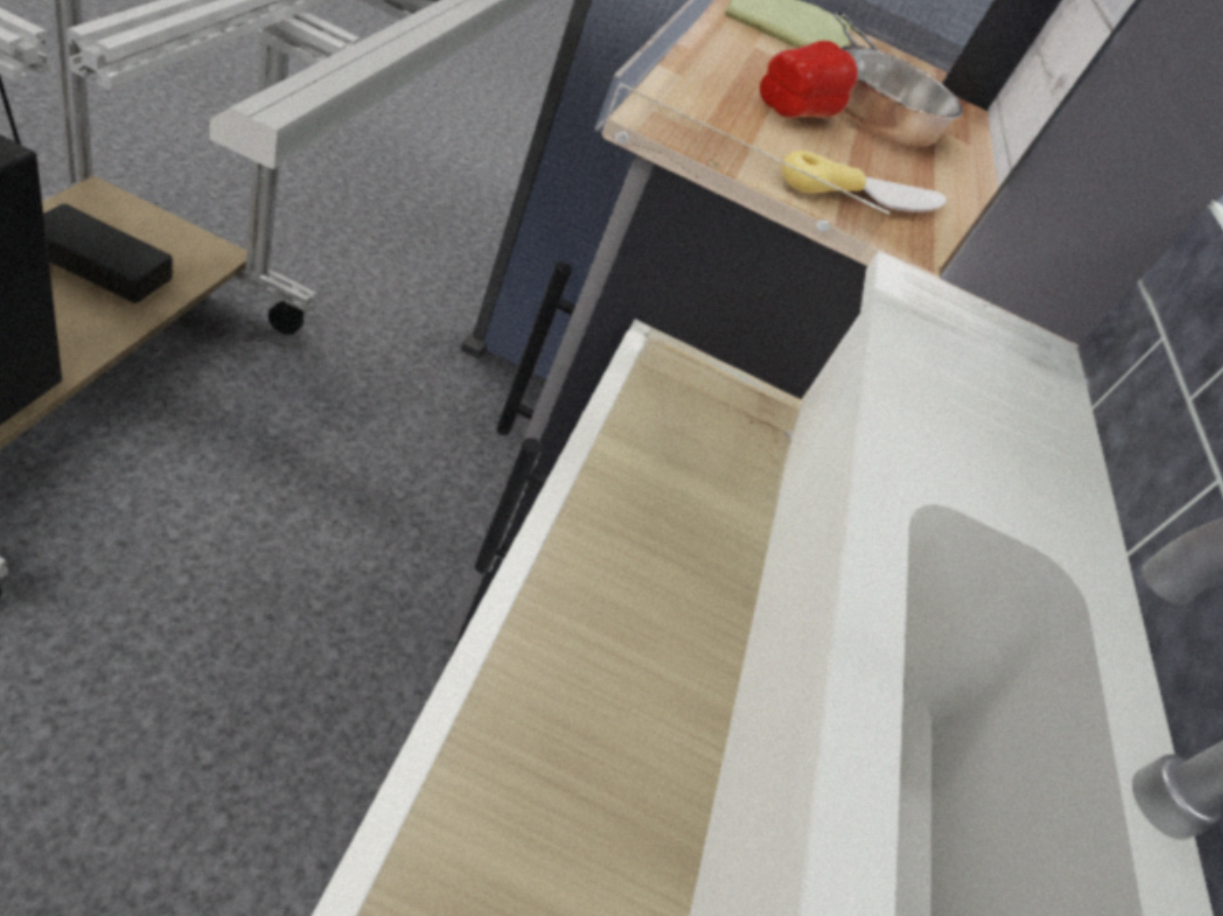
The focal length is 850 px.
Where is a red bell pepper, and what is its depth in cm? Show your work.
Location: (810, 83)
Edges: (760, 81), (856, 77)
Apparent size = √((856 − 760)² + (81 − 77)²) = 96 px
Actual size ≈ 6.2 cm
Depth = focal length × actual size ÷ apparent size = 850 × 6.2 ÷ 96 = 54.9 cm
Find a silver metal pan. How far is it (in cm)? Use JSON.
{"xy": [917, 114], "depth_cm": 57.5}
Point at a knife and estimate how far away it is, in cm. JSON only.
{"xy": [828, 172], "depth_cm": 47.4}
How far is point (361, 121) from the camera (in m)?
1.502
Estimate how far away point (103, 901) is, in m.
0.619
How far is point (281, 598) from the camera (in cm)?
82.7
